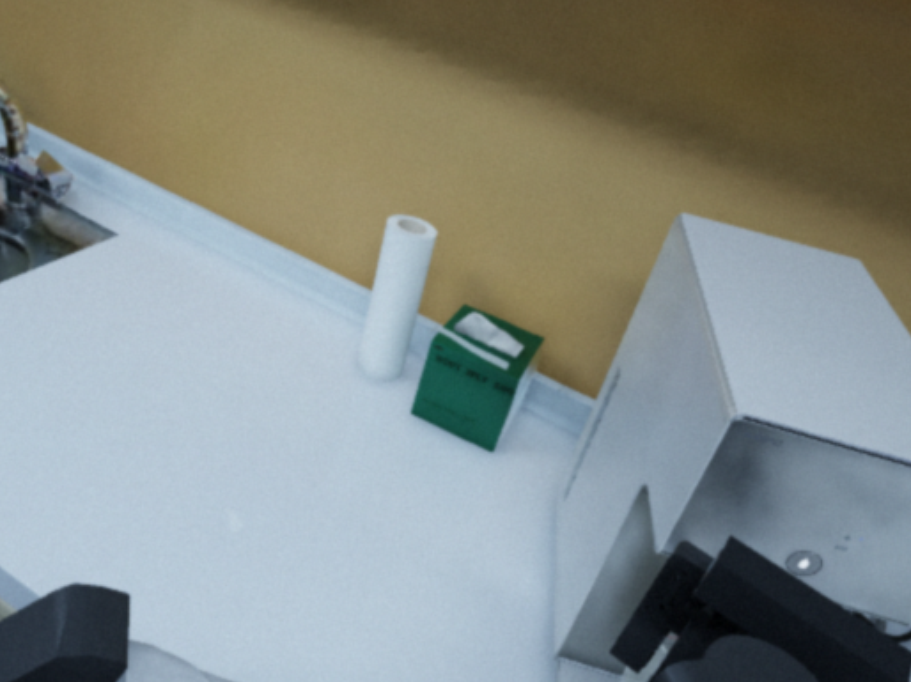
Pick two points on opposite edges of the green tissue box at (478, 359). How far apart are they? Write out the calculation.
Physical size ≈ 15.9 cm
Endpoints: (447, 431), (497, 317)
Apparent size = sqrt((497 - 447)^2 + (431 - 317)^2) = 124 px
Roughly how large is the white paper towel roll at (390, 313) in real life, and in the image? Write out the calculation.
Physical size ≈ 22.5 cm
Endpoints: (375, 380), (414, 216)
Apparent size = sqrt((414 - 375)^2 + (380 - 216)^2) = 169 px
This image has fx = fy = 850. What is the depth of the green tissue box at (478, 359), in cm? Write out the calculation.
Distance = focal length * physical size / apparent size = 850 * 15.9 / 124 = 109.0 cm
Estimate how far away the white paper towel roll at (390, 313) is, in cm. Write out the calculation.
Distance = focal length * physical size / apparent size = 850 * 22.5 / 169 = 113.2 cm
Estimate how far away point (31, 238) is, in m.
1.272
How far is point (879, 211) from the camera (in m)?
0.871
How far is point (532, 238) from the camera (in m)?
1.076
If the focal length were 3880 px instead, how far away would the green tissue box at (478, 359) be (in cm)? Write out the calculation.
Distance = focal length * physical size / apparent size = 3880 * 15.9 / 124 = 497.5 cm
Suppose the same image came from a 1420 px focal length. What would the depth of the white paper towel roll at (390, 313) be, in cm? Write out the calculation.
Distance = focal length * physical size / apparent size = 1420 * 22.5 / 169 = 189.1 cm
